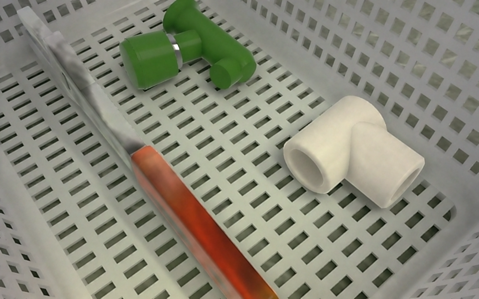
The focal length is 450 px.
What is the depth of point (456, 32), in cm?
21.2
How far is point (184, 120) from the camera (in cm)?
27.6
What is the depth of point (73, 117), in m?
0.29
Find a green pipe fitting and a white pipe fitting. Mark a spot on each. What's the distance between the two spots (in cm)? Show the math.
Green pipe fitting: at (211, 44), depth ≈ 28.3 cm
White pipe fitting: at (325, 146), depth ≈ 22.0 cm
Offset in the image plane ≈ 8.9 cm
Depth offset = 28.3 - 22.0 = 6.3 cm
Straight-line distance = sqrt(offset in the image plane^2 + depth offset^2) = sqrt(8.9^2 + 6.3^2) = 10.9 cm
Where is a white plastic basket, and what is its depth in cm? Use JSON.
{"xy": [463, 181], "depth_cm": 23.7}
